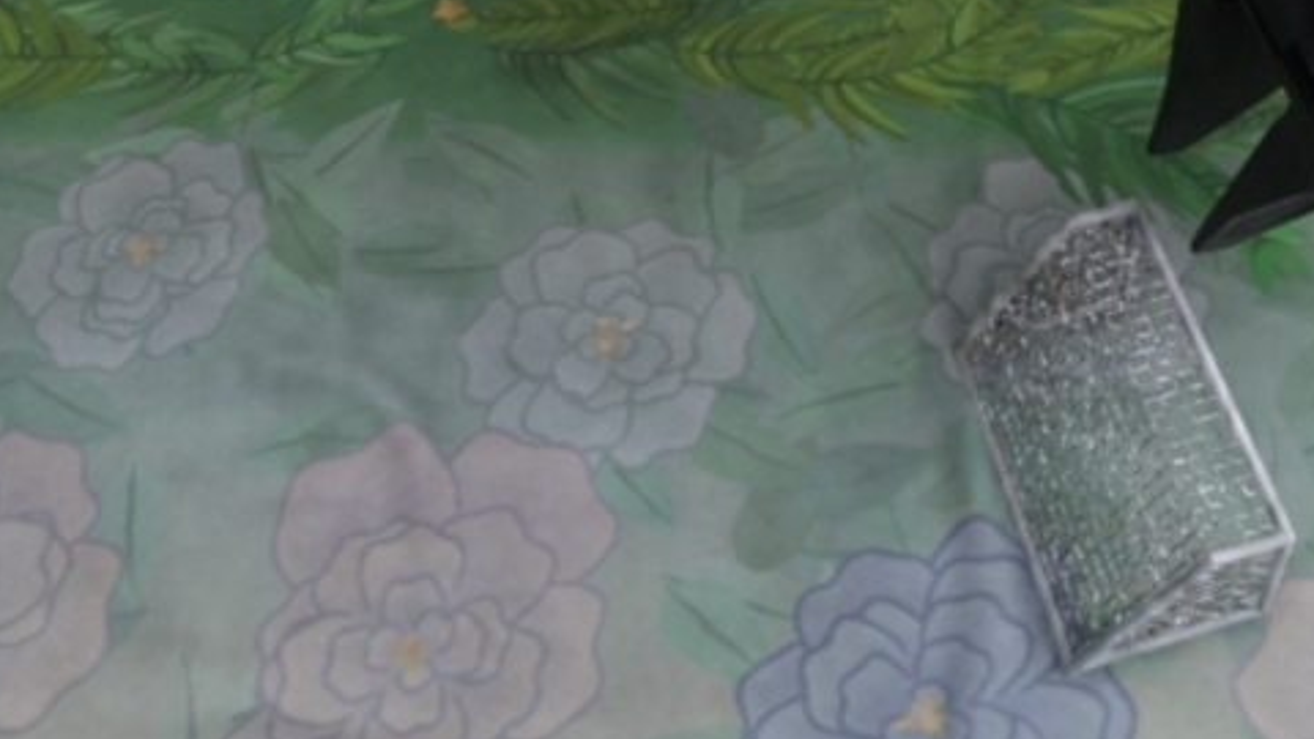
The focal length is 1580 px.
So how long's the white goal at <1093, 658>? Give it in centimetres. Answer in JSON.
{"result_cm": 12.4}

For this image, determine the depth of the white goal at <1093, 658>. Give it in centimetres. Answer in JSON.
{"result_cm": 44.9}

